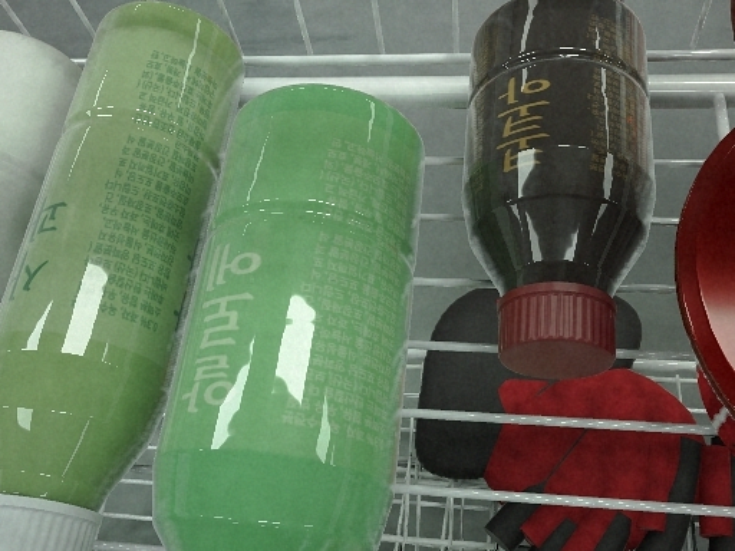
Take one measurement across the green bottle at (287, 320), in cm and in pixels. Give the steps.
Real span ≈ 5.8 cm
Endpoints: (188, 311), (408, 332)
Span in the image = √((408 − 188)² + (332 − 311)²) = 221 px
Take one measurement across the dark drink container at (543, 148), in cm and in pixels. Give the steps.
Real span ≈ 5.3 cm
Endpoints: (465, 148), (653, 148)
Span in the image = 653 − 465 = 188 px
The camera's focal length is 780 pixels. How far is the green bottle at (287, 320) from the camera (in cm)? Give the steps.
Distance from the camera = focal length × real span ÷ span in the image = 780 × 5.8 ÷ 221 = 20.5 cm
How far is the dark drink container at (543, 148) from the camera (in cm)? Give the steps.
Distance from the camera = focal length × real span ÷ span in the image = 780 × 5.3 ÷ 188 = 22.0 cm
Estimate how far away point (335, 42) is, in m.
0.818
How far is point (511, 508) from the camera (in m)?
0.439
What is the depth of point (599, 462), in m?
0.443
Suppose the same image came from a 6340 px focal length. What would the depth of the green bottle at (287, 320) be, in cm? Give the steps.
Distance from the camera = focal length × real span ÷ span in the image = 6340 × 5.8 ÷ 221 = 166.4 cm
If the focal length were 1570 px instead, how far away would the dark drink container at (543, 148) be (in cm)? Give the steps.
Distance from the camera = focal length × real span ÷ span in the image = 1570 × 5.3 ÷ 188 = 44.3 cm
